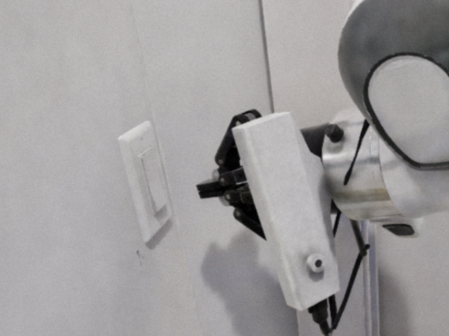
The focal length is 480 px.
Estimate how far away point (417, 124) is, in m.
0.25
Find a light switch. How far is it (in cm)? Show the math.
Pixel: (149, 159)
Endpoints: (147, 152), (161, 208)
Size in the image = sqrt((161 - 147)^2 + (208 - 152)^2) = 58 px
True size ≈ 6.2 cm
Depth = focal length * true size / size in the image = 480 * 6.2 / 58 = 51.3 cm
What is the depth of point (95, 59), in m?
0.43
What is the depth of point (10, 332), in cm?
31.9
